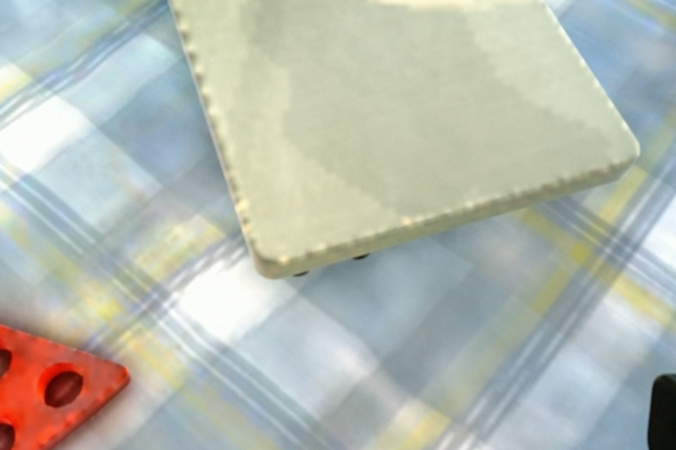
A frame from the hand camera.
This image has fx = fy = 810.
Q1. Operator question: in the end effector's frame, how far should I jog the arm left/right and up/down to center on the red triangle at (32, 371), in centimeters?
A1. Move 7.0 cm left and 5.4 cm down.

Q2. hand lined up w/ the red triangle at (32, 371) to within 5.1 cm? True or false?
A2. False

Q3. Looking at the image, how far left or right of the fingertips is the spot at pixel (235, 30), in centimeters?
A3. 1.5 cm left, roughly.

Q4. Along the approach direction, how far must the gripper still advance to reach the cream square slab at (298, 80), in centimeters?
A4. Something like 13.6 cm.

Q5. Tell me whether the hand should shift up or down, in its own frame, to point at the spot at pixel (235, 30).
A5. You'd move up.

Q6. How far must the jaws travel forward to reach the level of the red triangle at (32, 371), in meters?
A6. Close to 0.115 m.

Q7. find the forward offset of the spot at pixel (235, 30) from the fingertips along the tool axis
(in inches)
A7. 5.9 in more.

